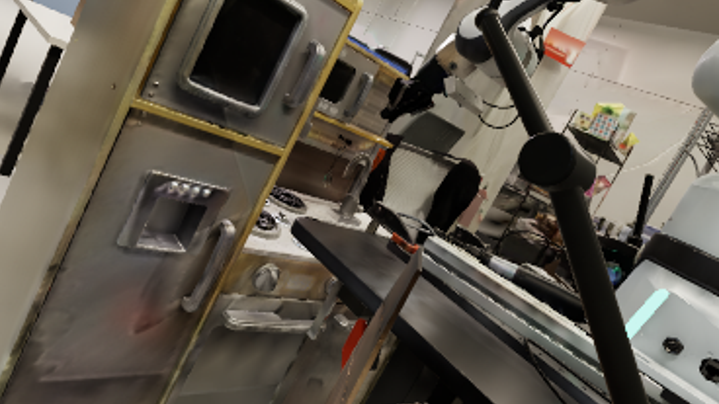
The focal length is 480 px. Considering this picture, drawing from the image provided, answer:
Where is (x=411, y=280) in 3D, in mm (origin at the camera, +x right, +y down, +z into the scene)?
(36, 55, 367)

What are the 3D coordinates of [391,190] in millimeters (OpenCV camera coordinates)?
(119, -59, 1963)

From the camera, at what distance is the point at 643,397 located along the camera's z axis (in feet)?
1.04

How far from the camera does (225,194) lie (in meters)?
0.74

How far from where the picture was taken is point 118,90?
1.930 ft

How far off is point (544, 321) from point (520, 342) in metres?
0.04

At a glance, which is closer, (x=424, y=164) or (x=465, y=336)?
(x=465, y=336)

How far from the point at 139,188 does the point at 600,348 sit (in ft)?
1.88

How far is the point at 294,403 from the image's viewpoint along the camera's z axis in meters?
1.15

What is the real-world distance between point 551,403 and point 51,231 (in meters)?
0.65

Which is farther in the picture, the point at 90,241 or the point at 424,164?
the point at 424,164

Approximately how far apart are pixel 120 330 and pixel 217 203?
0.822ft

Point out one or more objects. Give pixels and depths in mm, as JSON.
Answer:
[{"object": "oven door", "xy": [247, 344], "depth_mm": 960}, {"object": "appliance door", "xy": [254, 40], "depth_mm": 645}]

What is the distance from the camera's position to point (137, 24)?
0.59 m

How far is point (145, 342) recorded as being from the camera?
2.588 ft

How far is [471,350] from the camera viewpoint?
1.672 ft

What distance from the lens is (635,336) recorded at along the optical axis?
57.5 centimetres
